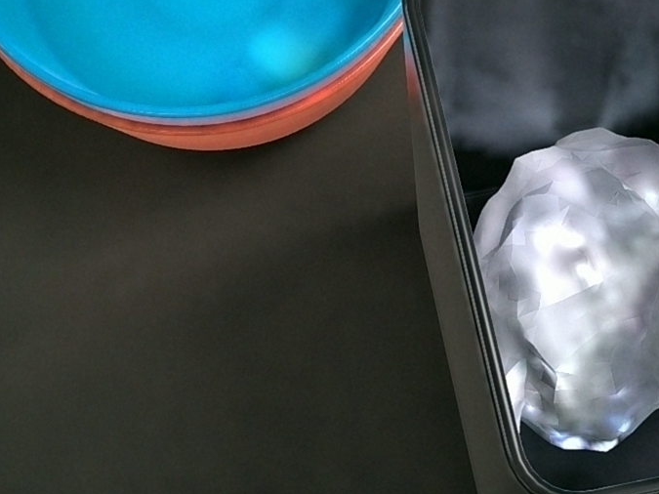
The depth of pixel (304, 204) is 400 mm.
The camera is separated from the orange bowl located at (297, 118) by 369 mm.
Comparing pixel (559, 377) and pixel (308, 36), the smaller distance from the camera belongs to pixel (559, 377).
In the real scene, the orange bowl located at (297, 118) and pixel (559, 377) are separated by 85 mm, point to point.
